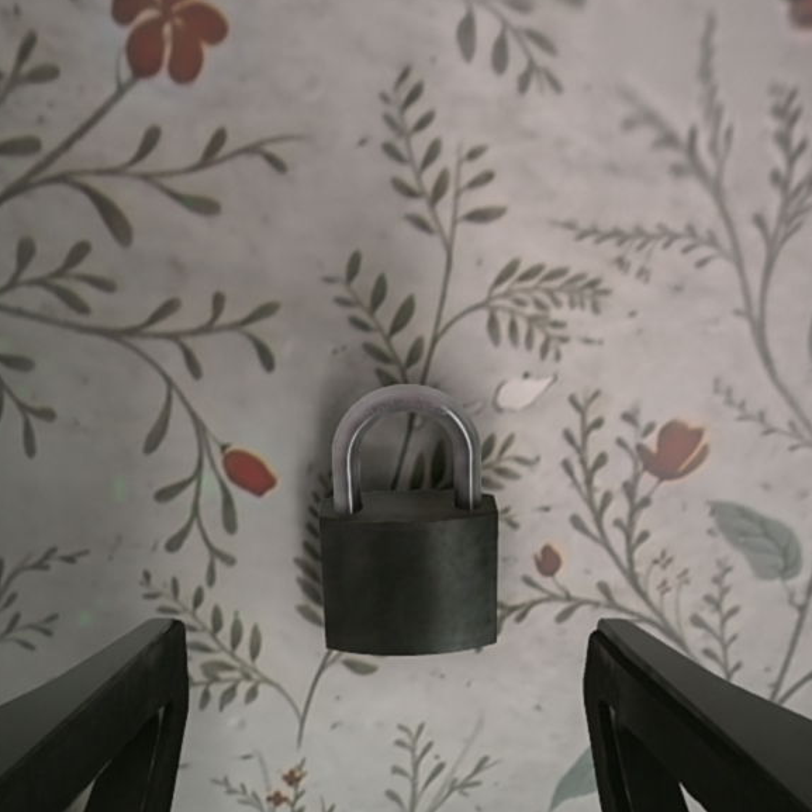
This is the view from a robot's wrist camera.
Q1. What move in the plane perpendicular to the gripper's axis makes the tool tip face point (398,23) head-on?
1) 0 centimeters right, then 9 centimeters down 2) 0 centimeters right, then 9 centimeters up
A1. 2

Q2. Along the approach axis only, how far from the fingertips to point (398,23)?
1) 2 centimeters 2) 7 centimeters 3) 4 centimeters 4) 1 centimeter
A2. 3

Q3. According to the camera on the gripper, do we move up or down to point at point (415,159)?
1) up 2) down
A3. 1

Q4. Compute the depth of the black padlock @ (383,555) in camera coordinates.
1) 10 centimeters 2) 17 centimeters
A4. 2

